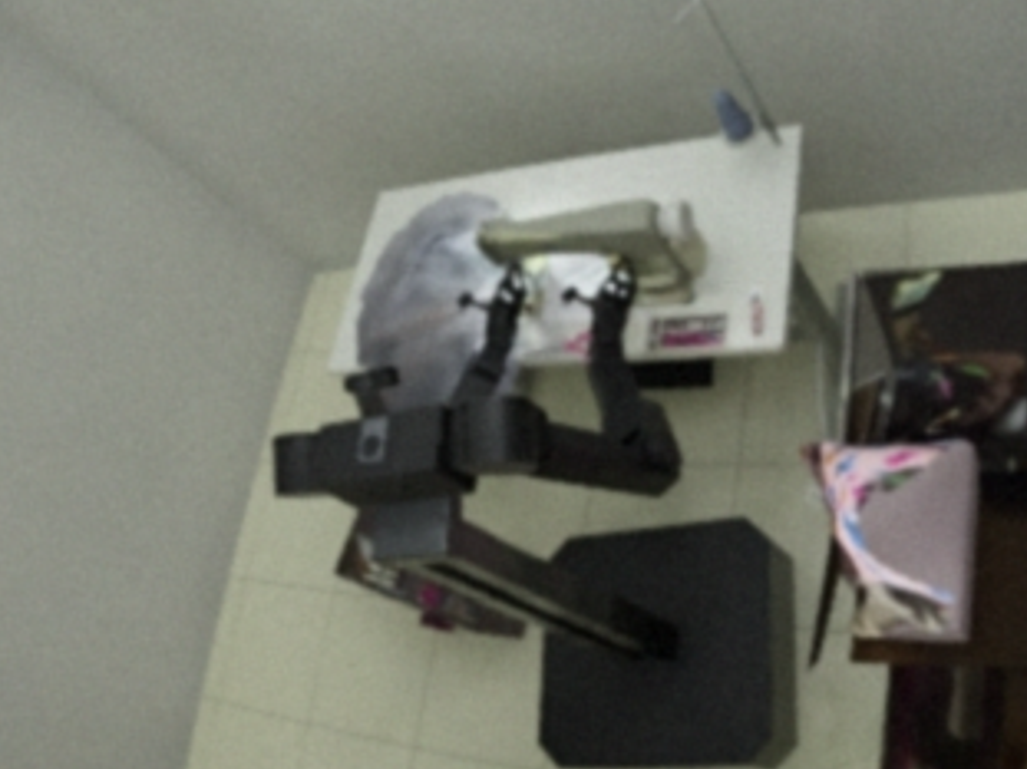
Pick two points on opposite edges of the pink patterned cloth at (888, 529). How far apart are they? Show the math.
Actual span: about 34.8 cm
Edge pixels: (888, 445), (888, 636)
Span in pixels = 636 - 445 = 191 px
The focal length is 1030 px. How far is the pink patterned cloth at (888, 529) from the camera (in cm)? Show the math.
Distance = focal length * actual span / span in pixels = 1030 * 34.8 / 191 = 187.7 cm
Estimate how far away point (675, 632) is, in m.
2.359
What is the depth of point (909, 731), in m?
1.968
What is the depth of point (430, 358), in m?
2.360
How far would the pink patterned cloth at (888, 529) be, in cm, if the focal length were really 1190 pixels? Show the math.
Distance = focal length * actual span / span in pixels = 1190 * 34.8 / 191 = 216.8 cm
